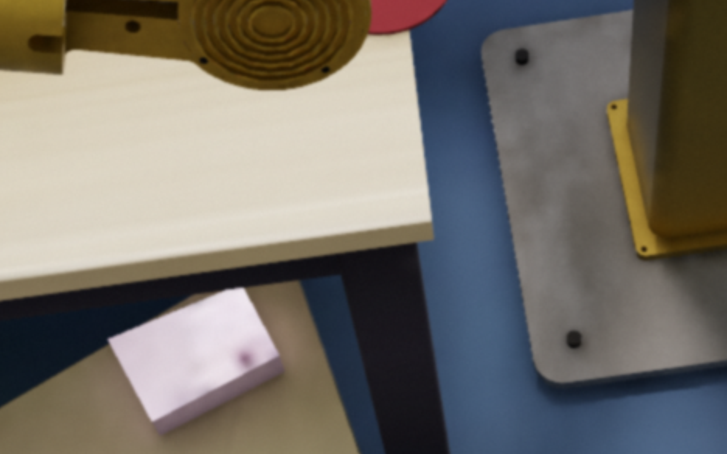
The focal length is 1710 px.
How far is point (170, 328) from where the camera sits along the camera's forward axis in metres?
1.342

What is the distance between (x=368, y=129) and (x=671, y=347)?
0.763m

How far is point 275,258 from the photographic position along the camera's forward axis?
106.5 centimetres

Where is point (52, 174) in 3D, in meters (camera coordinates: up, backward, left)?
(0.033, -1.089, 0.199)

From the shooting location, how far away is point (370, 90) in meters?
1.095

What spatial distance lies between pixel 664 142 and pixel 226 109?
65.9cm

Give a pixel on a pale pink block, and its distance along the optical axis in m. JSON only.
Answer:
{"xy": [174, 349], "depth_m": 1.333}

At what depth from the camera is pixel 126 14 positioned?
62.8 cm

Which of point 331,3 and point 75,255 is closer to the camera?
point 331,3

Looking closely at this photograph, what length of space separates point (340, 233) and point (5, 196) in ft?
0.717

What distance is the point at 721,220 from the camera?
177.8 centimetres

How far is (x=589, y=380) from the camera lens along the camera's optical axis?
1.747 m

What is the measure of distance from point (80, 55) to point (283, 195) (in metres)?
0.180

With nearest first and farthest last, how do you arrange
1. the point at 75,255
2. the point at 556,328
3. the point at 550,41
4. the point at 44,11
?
the point at 44,11 < the point at 75,255 < the point at 556,328 < the point at 550,41

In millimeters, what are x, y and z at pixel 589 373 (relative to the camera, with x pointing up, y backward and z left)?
(-150, -1748, -231)

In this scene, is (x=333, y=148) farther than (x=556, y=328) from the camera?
No

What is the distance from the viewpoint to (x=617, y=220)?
6.002 feet

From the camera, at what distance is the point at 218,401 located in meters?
1.334
